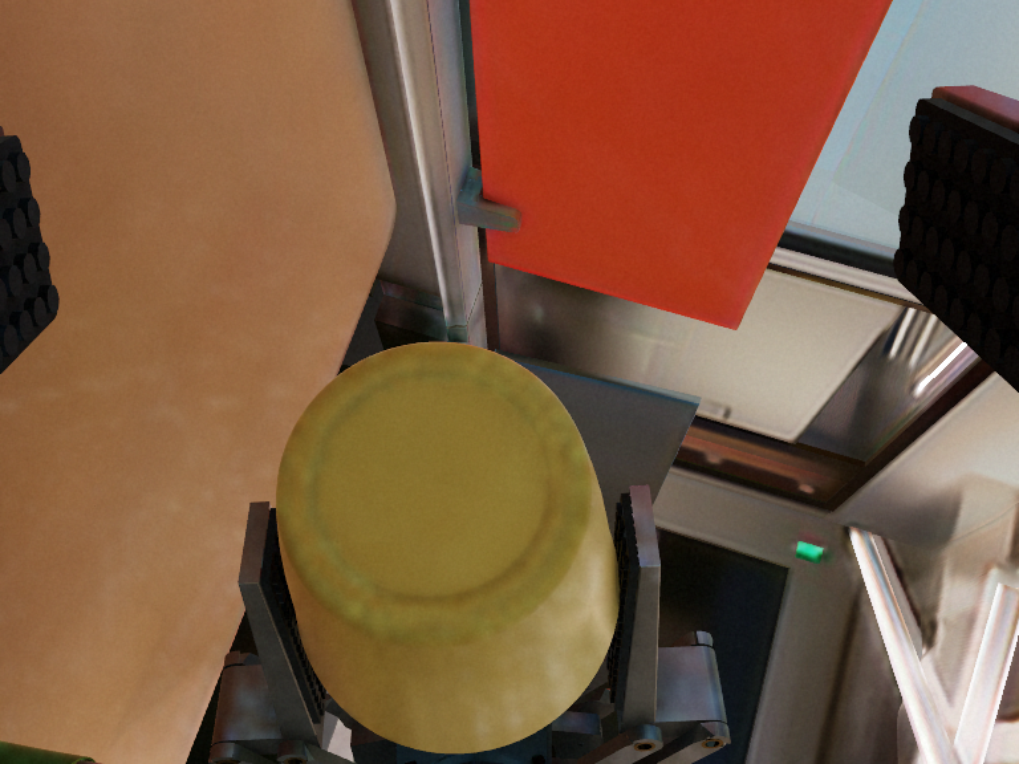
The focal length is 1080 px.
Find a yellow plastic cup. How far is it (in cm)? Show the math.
Pixel: (439, 458)
Edges: (287, 587), (604, 508)
Apparent size = sqrt((604 - 287)**2 + (587 - 508)**2) = 327 px
Physical size ~ 5.5 cm
Distance = focal length * physical size / apparent size = 1080 * 5.5 / 327 = 18.2 cm
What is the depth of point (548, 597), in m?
0.176
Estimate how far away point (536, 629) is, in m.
0.182
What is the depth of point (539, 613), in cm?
17.8
